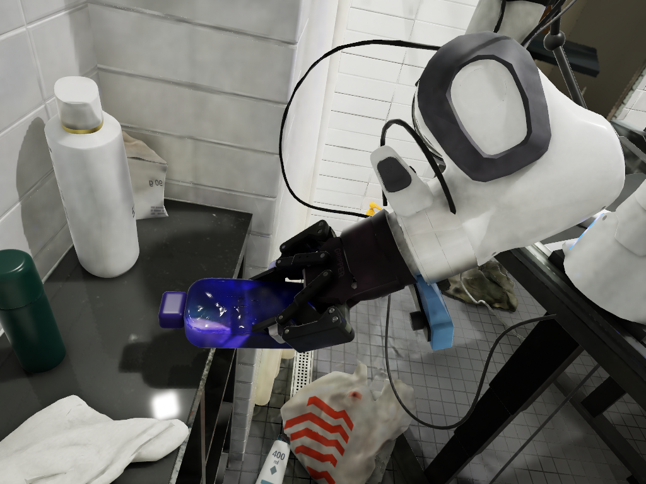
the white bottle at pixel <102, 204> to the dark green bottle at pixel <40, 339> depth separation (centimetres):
6.1
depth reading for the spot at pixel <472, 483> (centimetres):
131.1
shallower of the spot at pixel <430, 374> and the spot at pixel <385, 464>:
spot at pixel <385, 464>
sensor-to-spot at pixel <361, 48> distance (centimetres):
151.9
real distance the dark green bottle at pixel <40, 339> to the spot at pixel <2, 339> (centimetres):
8.5
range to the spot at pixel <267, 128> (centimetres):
56.7
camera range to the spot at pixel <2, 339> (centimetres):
42.8
